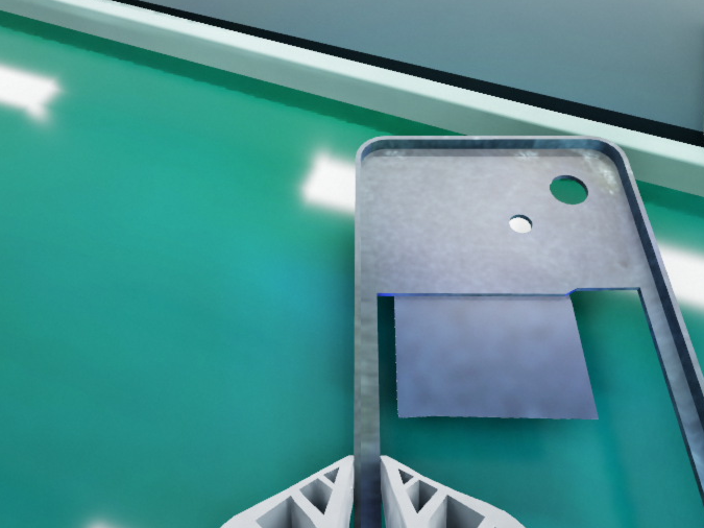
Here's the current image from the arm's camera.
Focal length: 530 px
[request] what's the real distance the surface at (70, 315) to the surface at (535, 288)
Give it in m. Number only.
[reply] 0.131
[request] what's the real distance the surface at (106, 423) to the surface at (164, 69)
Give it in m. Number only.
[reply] 0.142
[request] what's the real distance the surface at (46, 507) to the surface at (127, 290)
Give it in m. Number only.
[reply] 0.060
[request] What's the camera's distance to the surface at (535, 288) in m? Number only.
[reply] 0.131
